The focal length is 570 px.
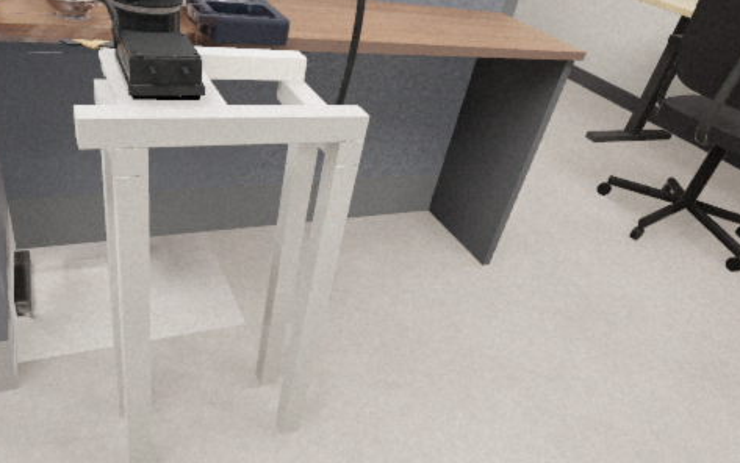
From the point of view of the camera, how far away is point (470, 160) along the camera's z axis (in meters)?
1.930

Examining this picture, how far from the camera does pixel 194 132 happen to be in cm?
71.3

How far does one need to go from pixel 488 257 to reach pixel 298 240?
0.986m

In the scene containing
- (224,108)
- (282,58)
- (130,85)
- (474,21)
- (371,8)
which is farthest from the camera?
(474,21)

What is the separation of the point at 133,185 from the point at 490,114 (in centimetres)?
134.3

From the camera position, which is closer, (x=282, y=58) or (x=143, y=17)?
(x=143, y=17)

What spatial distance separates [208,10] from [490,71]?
3.454ft

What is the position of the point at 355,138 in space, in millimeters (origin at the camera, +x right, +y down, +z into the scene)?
(-21, -137, 837)

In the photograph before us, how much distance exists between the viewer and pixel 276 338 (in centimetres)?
121.9

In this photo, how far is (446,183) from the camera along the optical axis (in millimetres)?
2051

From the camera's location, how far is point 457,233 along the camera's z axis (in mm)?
2022

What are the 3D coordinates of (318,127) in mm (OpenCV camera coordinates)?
(-73, -146, 796)

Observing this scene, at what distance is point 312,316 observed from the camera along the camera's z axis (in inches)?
40.08

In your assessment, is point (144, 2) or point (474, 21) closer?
point (144, 2)

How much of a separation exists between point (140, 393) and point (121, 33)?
57.3 cm

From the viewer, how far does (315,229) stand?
36.82 inches

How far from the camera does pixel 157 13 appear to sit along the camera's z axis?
0.756 metres
